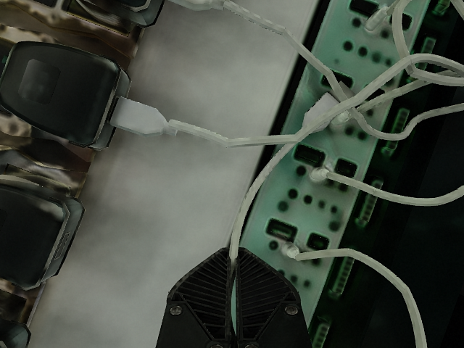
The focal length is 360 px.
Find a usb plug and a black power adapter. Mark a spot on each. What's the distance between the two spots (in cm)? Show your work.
Usb plug: pixel (141, 114), depth ≈ 17.5 cm
Black power adapter: pixel (64, 101), depth ≈ 16.5 cm
Gap across the image ≈ 3.3 cm
Depth gap = 17.5 − 16.5 = 1.0 cm
Total distance = √(gap across the image² + depth gap²) = √(3.3² + 1.0²) = 3.4 cm
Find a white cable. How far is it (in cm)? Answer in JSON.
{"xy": [420, 336], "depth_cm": 15.1}
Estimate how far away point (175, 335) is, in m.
0.12
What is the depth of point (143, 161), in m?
0.22
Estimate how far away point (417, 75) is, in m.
0.16
